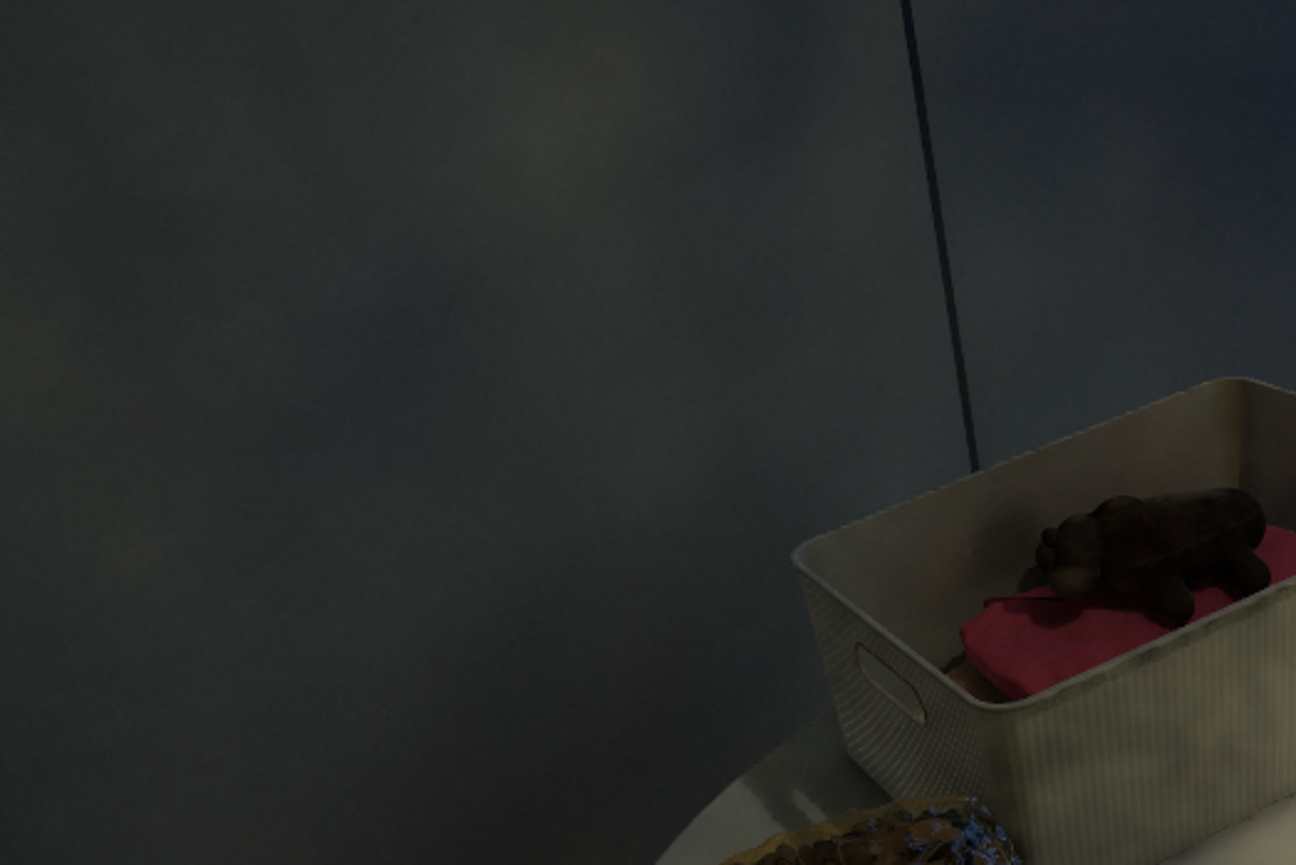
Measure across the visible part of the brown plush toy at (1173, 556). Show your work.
Physical span ≈ 14.3 cm
Edges: (1041, 567), (1253, 550)
Apparent span = √((1253 − 1041)² + (567 − 550)²) = 213 px
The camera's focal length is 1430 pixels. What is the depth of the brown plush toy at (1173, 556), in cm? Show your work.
Distance = focal length × physical span / apparent span = 1430 × 14.3 / 213 = 96.0 cm
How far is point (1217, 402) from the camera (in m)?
1.065
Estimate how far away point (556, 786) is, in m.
1.206
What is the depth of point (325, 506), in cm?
101.2
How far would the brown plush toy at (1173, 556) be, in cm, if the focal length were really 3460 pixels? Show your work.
Distance = focal length × physical span / apparent span = 3460 × 14.3 / 213 = 232.3 cm
